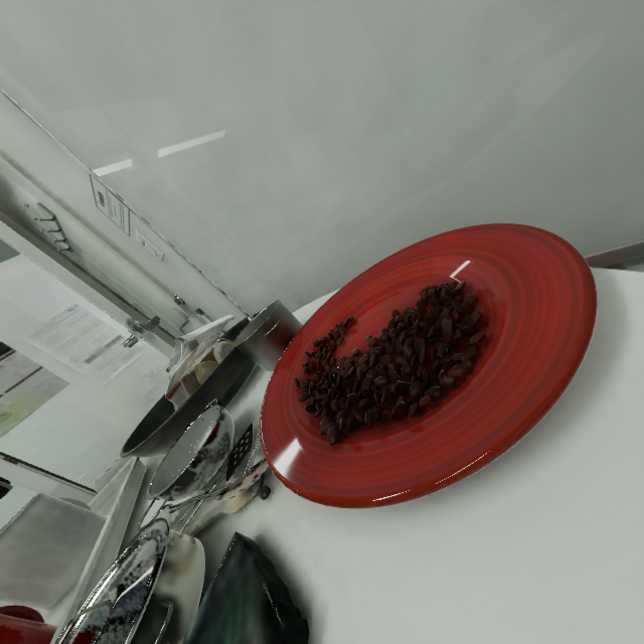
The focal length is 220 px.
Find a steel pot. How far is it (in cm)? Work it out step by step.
Position in the image: (270, 344)
Edge pixels: (251, 359), (287, 309)
Span in the image = √((287 - 251)² + (359 - 309)²) = 62 px
Actual span ≈ 8.5 cm
Depth = focal length × actual span / span in the image = 220 × 8.5 / 62 = 30.2 cm
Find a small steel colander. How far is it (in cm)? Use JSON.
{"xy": [207, 448], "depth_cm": 20.1}
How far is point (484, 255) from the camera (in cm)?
16.6
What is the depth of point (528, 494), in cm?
8.0
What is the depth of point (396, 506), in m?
0.104
